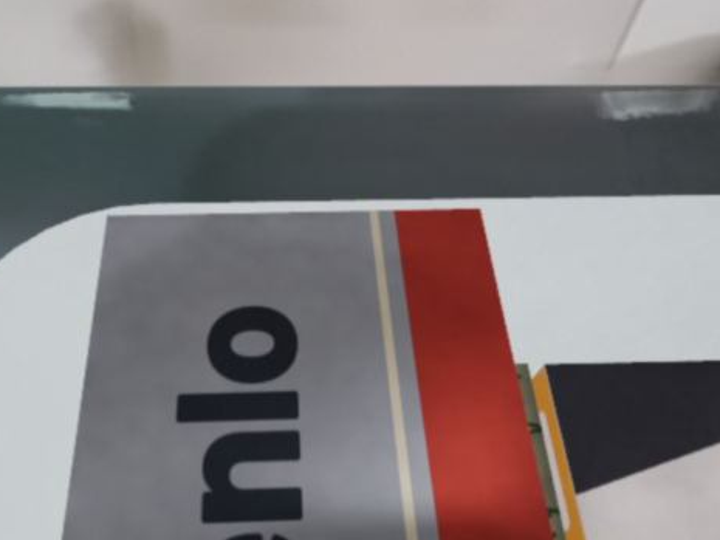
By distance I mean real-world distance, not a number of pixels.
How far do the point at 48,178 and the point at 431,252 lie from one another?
0.164 meters

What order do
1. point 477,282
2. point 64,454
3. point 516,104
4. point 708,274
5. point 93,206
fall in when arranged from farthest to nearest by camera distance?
point 516,104
point 93,206
point 708,274
point 64,454
point 477,282

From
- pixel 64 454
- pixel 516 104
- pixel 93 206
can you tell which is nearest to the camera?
pixel 64 454

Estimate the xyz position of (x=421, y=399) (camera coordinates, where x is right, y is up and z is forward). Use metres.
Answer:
(0.009, -0.020, 0.098)

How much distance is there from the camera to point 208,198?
220 millimetres

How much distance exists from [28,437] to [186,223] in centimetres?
6.4

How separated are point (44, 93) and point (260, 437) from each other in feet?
0.674

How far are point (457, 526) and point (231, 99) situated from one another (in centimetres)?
19.9

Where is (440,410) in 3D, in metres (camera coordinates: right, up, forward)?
(0.012, -0.022, 0.097)

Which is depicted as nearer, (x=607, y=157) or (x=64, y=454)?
(x=64, y=454)

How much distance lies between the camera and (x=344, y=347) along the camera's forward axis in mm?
102

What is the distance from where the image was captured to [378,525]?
87 mm

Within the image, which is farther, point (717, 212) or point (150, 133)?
point (150, 133)

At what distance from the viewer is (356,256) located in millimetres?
112

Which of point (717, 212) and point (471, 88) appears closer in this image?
point (717, 212)

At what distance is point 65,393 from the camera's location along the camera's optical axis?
0.143 m

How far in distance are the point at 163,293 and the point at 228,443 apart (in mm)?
29

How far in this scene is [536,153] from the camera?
0.805ft

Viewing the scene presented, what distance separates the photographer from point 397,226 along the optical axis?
0.116 metres

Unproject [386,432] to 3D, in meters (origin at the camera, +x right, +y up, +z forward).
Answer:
(0.004, -0.025, 0.094)

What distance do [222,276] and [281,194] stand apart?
0.395ft

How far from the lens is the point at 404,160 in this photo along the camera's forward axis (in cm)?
23.8

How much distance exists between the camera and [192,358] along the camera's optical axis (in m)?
0.098
